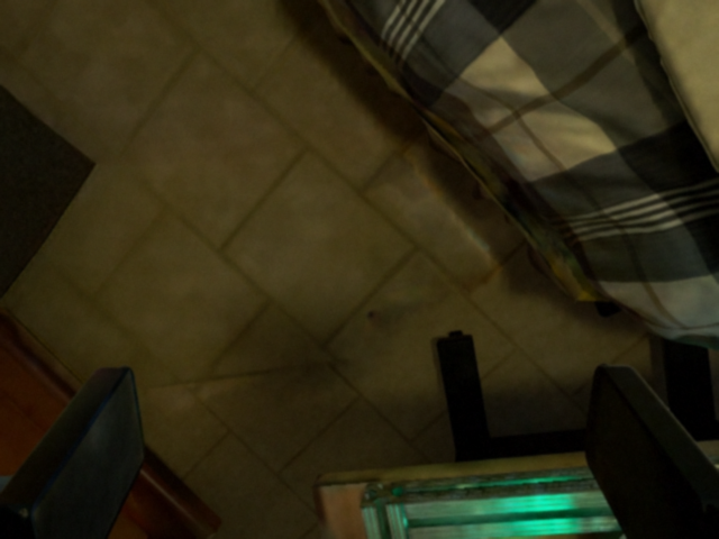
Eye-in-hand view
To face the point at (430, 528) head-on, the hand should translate 0.059 meters right and 0.317 meters down.
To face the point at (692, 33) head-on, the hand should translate 0.229 meters right and 0.070 meters up.
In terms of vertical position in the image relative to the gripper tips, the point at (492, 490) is further down.
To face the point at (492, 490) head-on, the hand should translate 0.109 meters right and 0.283 meters down.
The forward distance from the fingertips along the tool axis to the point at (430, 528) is 0.282 meters.
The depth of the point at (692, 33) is 0.415 meters.
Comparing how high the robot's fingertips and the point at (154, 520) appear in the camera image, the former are higher.
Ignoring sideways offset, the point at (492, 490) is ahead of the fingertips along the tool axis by 0.289 meters.
